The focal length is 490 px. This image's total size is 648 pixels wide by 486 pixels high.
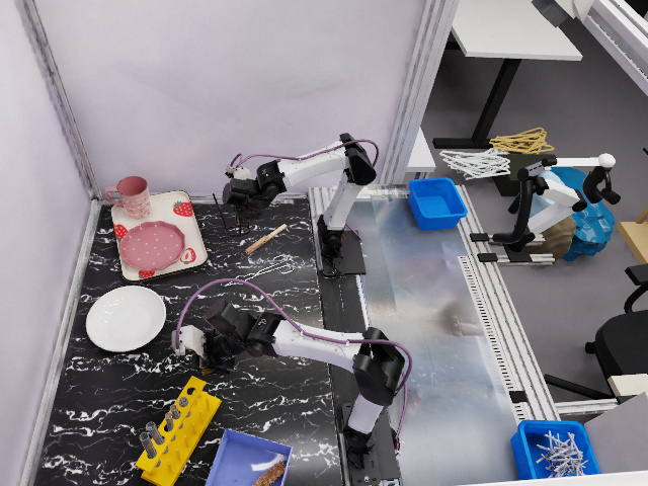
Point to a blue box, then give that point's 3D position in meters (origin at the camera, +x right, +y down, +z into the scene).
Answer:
(247,462), at (-0.185, 0.530, 1.179)

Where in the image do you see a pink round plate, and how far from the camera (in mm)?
[159, 249], 1541 mm

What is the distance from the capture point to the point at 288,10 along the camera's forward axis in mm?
1321

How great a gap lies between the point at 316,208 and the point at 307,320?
46.2 cm

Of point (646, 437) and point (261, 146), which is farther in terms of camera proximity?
point (261, 146)

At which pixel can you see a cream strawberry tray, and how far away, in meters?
(164, 209), 1.662 meters

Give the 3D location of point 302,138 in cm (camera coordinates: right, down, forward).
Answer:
(-7.4, -35.7, 166.2)

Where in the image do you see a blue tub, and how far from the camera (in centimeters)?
(434, 193), 182.6 centimeters

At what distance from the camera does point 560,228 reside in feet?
8.041

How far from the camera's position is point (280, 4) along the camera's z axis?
1306 mm

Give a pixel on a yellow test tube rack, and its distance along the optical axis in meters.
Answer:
(177, 456), 1.128 meters

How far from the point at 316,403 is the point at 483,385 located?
1.557 ft

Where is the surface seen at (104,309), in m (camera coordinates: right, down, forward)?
(-0.619, 0.187, 1.378)

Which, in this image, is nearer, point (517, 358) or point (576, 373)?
point (517, 358)

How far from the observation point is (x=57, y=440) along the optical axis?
3.823 feet

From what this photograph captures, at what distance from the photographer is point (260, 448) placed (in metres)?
1.198

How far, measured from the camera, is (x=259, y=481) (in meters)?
1.131

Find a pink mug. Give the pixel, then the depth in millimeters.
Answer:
[135, 210], 1578 millimeters

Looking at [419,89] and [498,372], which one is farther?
[419,89]

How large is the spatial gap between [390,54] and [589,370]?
1797mm

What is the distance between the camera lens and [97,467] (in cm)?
113.8

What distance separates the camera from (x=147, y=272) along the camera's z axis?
1491 millimetres

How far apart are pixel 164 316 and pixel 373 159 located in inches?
35.62
